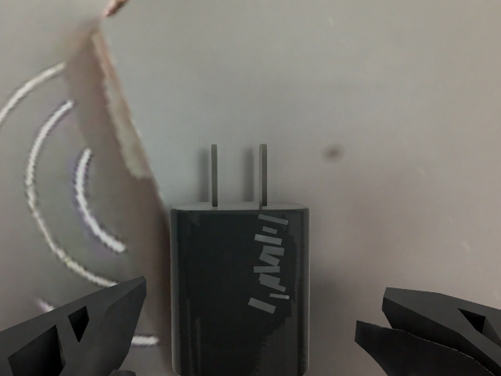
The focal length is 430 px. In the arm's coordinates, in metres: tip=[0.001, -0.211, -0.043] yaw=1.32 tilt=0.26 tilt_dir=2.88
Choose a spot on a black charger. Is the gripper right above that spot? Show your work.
Black charger: pixel (259, 290)
Going straight down, the gripper lands at: (252, 305)
Error right in the image ≈ 0.001 m
Error up in the image ≈ 0.004 m
Image right, in the arm's axes = (cos(yaw), sin(yaw)) = (cos(1.32), sin(1.32)) = (0.248, 0.969)
Image up, in the arm's axes = (-sin(yaw), cos(yaw)) = (-0.969, 0.248)
Move = error right × image right + error up × image up = 0.001 × (0.248, 0.969) + 0.004 × (-0.969, 0.248) = (-0.004, 0.002) m
Goal = tip + move = (0.001, -0.211) + (-0.004, 0.002) = (-0.003, -0.209) m
Length of the move = √((-0.004)² + 0.002²) = 0.004 m
Lined up (within 0.02 m)? 0.004 < 0.02, so yes
